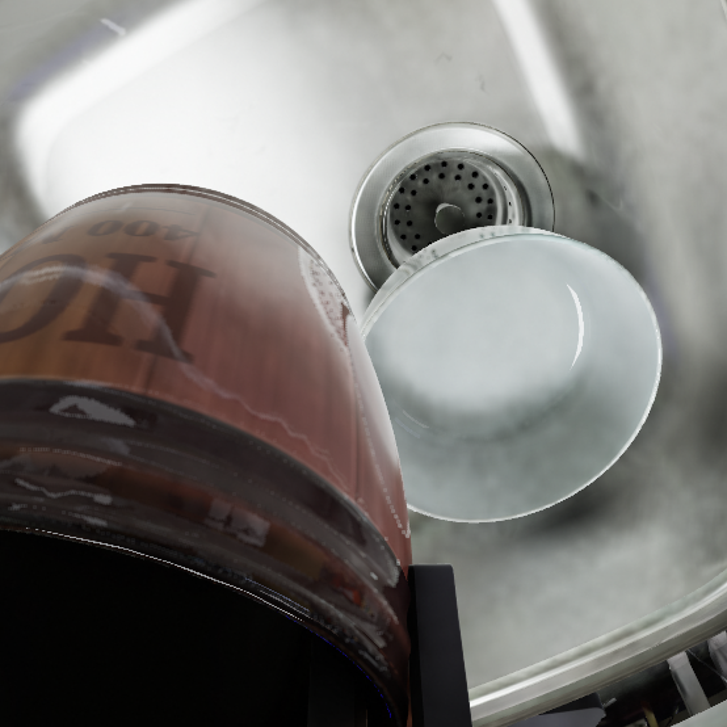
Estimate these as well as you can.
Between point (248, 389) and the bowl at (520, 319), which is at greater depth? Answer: the bowl at (520, 319)
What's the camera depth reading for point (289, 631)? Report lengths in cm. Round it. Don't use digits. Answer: fourteen centimetres
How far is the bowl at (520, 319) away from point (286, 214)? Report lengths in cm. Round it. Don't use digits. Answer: fifteen centimetres
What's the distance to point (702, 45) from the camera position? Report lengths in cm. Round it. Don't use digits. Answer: twenty-one centimetres
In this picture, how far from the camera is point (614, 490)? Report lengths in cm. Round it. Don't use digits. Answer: forty-three centimetres
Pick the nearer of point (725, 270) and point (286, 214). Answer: point (725, 270)
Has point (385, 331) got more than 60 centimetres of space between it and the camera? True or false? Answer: false
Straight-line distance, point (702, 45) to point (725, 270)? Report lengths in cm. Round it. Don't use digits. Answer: twelve centimetres
